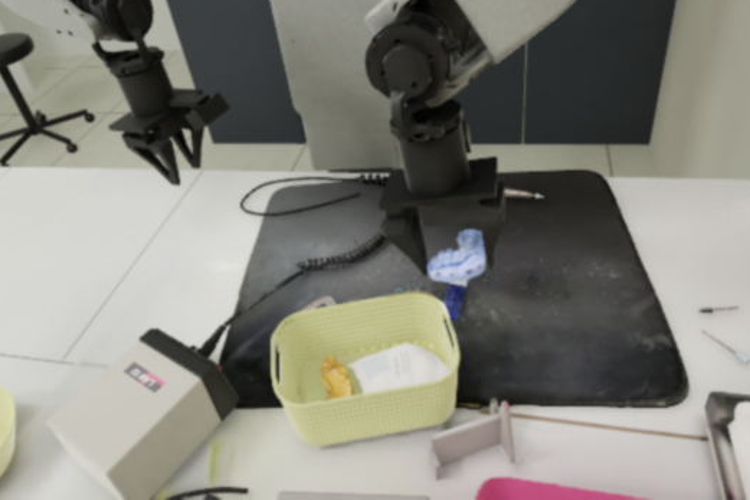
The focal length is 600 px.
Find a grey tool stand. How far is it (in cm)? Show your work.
Location: (442, 444)
Edge pixels: (431, 447), (512, 428)
Size in the image = √((512 - 431)² + (447 - 428)²) = 83 px
Physical size ≈ 7.3 cm
Depth = focal length × physical size / size in the image = 600 × 7.3 / 83 = 52.8 cm
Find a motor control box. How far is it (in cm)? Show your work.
Location: (111, 421)
Edge pixels: (118, 358), (197, 446)
Size in the image = √((197 - 118)² + (446 - 358)²) = 118 px
Physical size ≈ 12.0 cm
Depth = focal length × physical size / size in the image = 600 × 12.0 / 118 = 61.0 cm
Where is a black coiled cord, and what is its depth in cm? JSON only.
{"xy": [372, 244], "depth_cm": 79.6}
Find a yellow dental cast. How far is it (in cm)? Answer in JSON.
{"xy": [337, 375], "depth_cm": 61.8}
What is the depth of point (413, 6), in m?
0.487
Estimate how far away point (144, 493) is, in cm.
55.8
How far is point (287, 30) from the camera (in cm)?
93.5
